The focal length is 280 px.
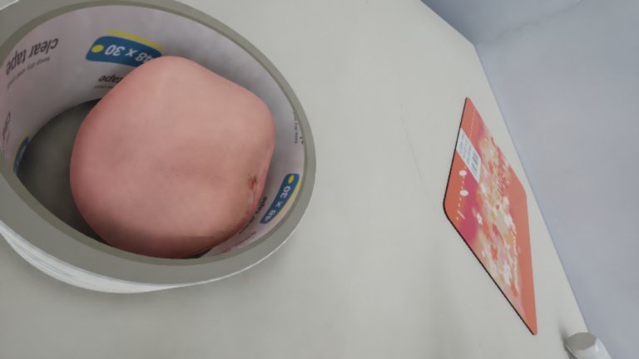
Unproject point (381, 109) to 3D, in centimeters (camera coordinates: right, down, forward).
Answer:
(5.5, -6.2, 25.2)

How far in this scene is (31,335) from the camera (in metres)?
0.079

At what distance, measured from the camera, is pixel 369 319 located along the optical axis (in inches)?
6.46

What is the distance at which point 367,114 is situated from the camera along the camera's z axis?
23.4cm

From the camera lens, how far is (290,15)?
207 mm

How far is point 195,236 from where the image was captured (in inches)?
2.96

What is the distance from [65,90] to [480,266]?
1.088ft

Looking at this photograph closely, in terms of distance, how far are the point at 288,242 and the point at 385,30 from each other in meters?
0.276

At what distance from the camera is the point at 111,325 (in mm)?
91

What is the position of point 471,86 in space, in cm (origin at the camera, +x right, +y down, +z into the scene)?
(26.0, -16.0, 48.6)

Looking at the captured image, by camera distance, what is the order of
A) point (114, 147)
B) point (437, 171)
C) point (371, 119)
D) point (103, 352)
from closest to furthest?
point (114, 147) < point (103, 352) < point (371, 119) < point (437, 171)

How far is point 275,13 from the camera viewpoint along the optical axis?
0.644 feet

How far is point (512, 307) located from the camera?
1.000ft

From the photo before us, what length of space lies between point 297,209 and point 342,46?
0.195 metres

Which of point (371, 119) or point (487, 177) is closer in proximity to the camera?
point (371, 119)

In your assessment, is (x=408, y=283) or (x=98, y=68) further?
(x=408, y=283)

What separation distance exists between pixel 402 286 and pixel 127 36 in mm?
196
